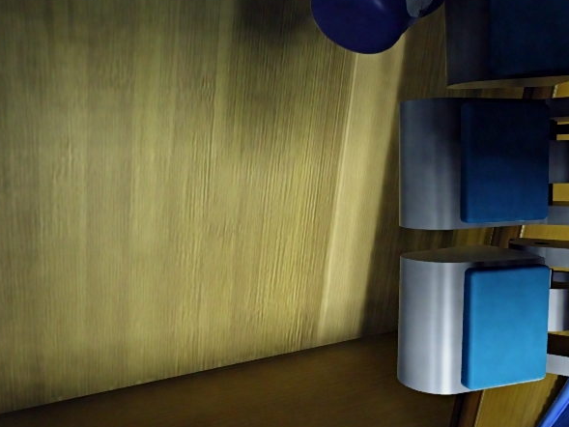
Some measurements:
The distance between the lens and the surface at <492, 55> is 11.6cm.
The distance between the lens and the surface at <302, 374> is 31.1cm.
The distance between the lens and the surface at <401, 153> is 10.3cm.
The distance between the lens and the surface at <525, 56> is 11.5cm.
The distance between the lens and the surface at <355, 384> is 30.6cm.
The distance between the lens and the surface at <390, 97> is 31.0cm.
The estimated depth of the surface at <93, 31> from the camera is 22.5cm.
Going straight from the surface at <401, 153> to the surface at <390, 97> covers 21.8cm.
